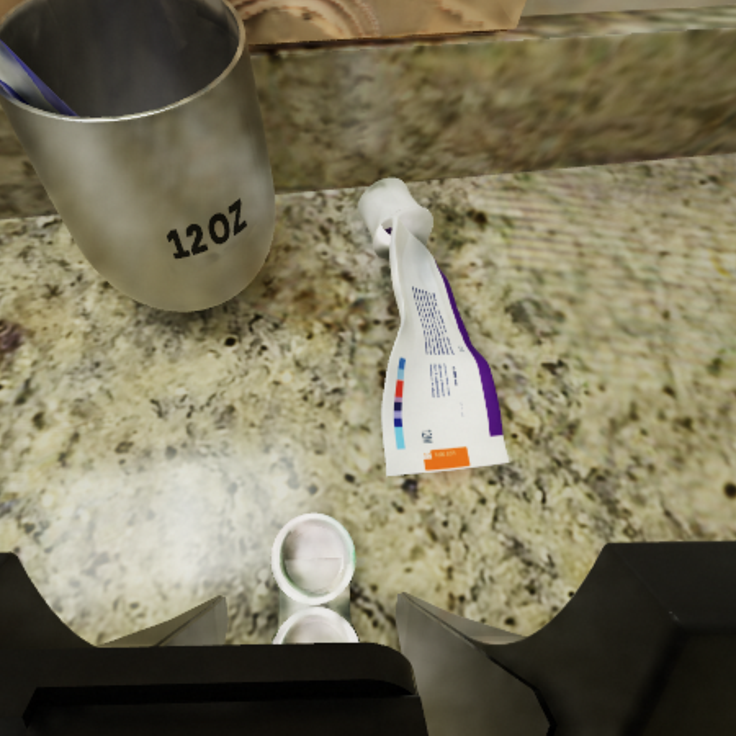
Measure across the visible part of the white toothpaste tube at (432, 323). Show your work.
True span ≈ 12.4 cm
Endpoints: (421, 206), (447, 471)
Apparent span = √((447 − 421)² + (471 − 206)²) = 266 px
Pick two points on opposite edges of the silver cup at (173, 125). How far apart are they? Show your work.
True span ≈ 7.7 cm
Endpoints: (46, 191), (255, 83)
Apparent span = √((255 − 46)² + (191 − 83)²) = 235 px
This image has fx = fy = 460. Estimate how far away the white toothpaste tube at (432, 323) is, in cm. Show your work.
Depth = focal length × true span ÷ apparent span = 460 × 12.4 ÷ 266 = 21.4 cm
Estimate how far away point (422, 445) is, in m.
0.20
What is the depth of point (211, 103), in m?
0.14
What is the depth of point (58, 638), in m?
0.06
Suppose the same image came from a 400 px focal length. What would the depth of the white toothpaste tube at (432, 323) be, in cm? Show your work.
Depth = focal length × true span ÷ apparent span = 400 × 12.4 ÷ 266 = 18.6 cm
